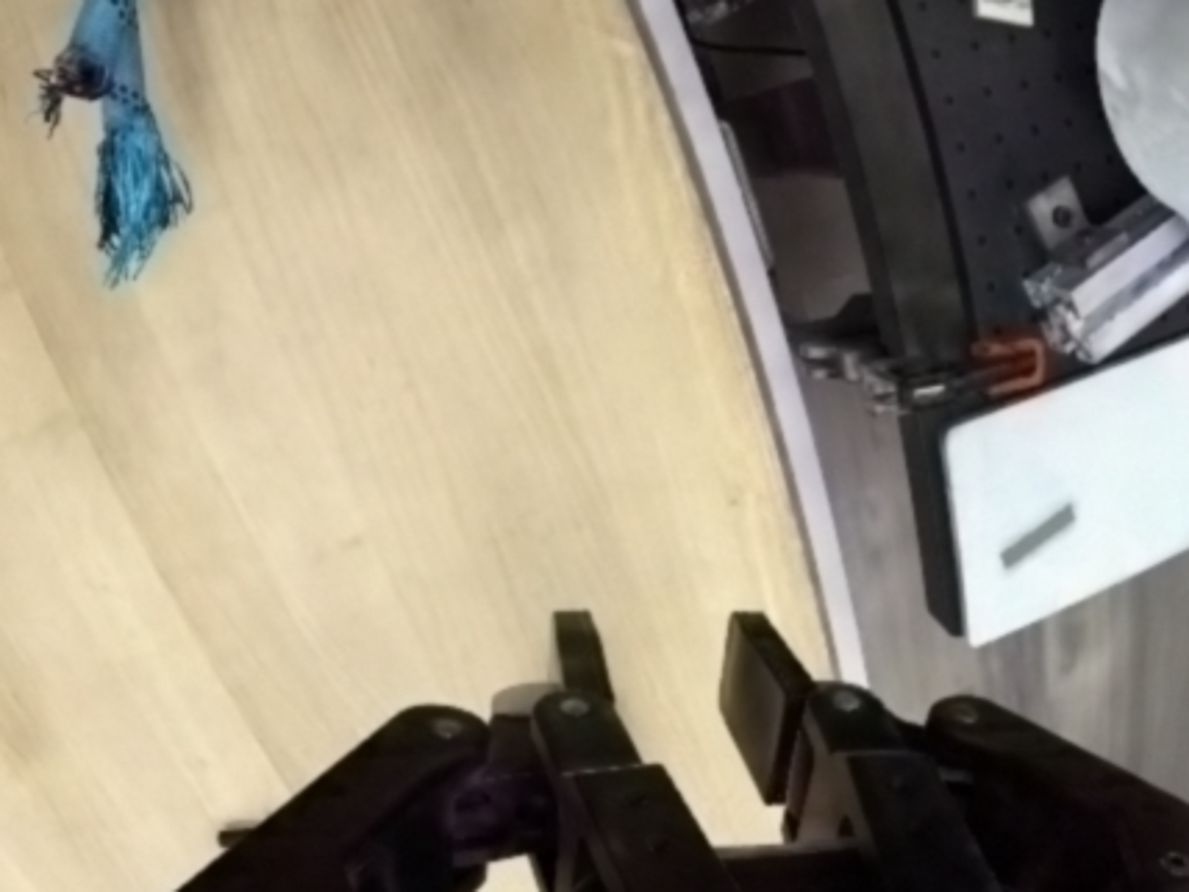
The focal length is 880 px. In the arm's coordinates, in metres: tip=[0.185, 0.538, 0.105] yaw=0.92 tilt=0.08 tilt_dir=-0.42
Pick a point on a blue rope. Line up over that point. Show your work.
Blue rope: pixel (131, 112)
Spot straight below the gripper: (577, 441)
Offset right in the picture ≈ -0.132 m
Offset up in the picture ≈ 0.109 m
Picture right, in the arm's axes = (cos(yaw), sin(yaw)) = (cos(0.92), sin(0.92)) = (0.606, 0.796)
Picture up, in the arm's axes = (-sin(yaw), cos(yaw)) = (-0.796, 0.606)
Move = offset right × picture right + offset up × picture up = -0.132 × (0.606, 0.796) + 0.109 × (-0.796, 0.606) = (-0.167, -0.039) m
Target = tip + move = (0.185, 0.538) + (-0.167, -0.039) = (0.018, 0.499) m
Distance to move = √((-0.167)² + (-0.039)²) = 0.171 m
Lined up to begin with (within 0.02 m)? 0.171 ≥ 0.02, so no
